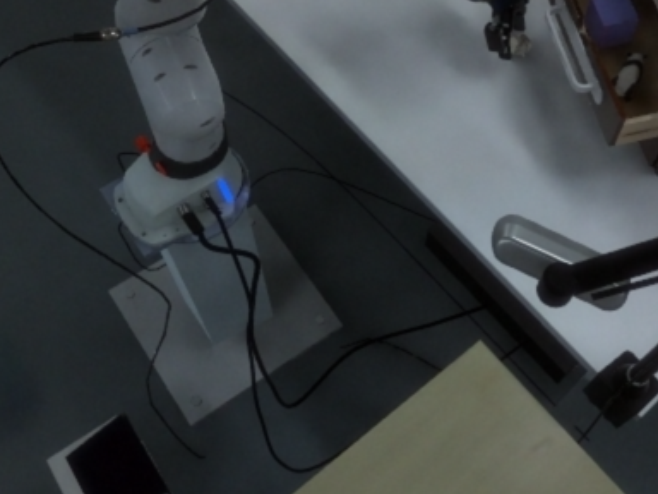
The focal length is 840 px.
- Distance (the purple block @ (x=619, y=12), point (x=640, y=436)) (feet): 4
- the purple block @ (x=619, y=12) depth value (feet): 4
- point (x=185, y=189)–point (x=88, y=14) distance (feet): 4
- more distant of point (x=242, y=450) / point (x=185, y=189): point (x=242, y=450)
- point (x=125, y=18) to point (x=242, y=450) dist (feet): 4
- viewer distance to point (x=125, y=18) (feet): 4
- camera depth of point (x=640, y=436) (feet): 6
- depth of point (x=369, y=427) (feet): 6
